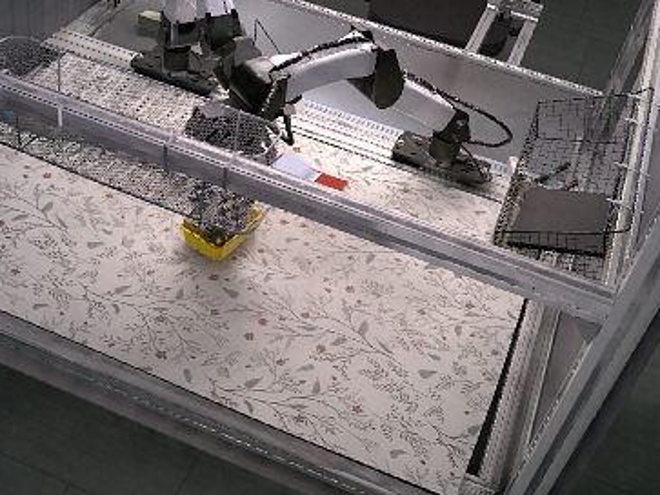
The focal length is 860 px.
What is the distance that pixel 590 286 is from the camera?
895 millimetres

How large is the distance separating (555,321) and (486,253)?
722 mm

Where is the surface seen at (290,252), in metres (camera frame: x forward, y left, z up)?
(1.553, 0.073, -0.008)

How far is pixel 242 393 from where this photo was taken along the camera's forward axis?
1.303 metres

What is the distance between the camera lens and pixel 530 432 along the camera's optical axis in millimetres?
1390

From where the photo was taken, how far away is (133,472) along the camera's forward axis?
2022 millimetres

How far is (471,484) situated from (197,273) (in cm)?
56.8

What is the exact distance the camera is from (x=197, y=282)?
1.460m

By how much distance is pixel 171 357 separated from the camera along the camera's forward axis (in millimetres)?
1332

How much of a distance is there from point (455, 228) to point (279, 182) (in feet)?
2.587

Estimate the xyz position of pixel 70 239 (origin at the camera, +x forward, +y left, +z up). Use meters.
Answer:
(1.488, 0.456, 0.014)

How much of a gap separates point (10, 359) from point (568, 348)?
89.6cm

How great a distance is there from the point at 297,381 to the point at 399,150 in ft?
2.110

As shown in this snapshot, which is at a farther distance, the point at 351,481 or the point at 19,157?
the point at 19,157

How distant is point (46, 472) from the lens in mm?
1984

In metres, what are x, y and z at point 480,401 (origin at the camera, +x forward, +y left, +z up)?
(1.368, -0.236, -0.242)

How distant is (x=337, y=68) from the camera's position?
1.400 metres

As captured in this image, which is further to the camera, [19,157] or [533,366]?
[19,157]

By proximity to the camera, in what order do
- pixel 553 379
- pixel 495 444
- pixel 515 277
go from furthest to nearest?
1. pixel 553 379
2. pixel 495 444
3. pixel 515 277

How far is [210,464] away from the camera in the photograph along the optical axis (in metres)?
2.072

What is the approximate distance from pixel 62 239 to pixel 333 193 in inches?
28.38

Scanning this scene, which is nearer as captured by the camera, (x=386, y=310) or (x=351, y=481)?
(x=351, y=481)

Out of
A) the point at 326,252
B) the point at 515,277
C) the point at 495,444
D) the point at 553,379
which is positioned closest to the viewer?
the point at 515,277
